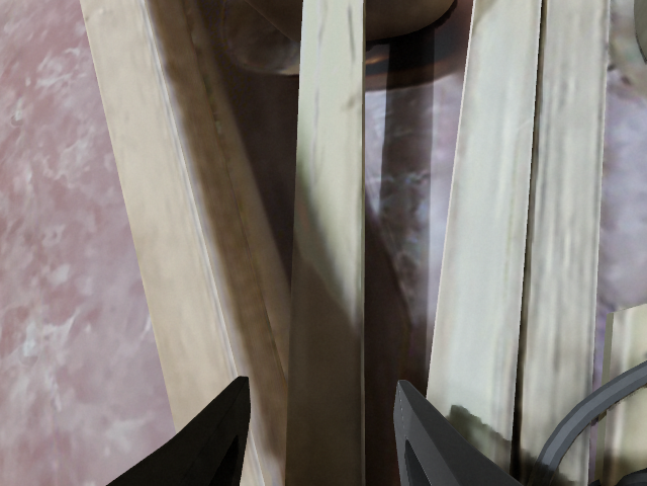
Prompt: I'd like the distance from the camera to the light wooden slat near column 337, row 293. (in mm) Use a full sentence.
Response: The scene depth at the light wooden slat near column 337, row 293 is 131 mm.

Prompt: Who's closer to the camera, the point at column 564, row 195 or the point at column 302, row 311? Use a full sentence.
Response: Of the point at column 564, row 195 and the point at column 302, row 311, the shallower in depth is the point at column 302, row 311.

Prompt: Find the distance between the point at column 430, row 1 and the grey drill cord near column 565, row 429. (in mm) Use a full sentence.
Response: distance from the point at column 430, row 1 to the grey drill cord near column 565, row 429 is roughly 206 mm

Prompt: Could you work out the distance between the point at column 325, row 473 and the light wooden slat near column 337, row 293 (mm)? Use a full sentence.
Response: Measured in 3D, the distance from the point at column 325, row 473 to the light wooden slat near column 337, row 293 is 60 mm.

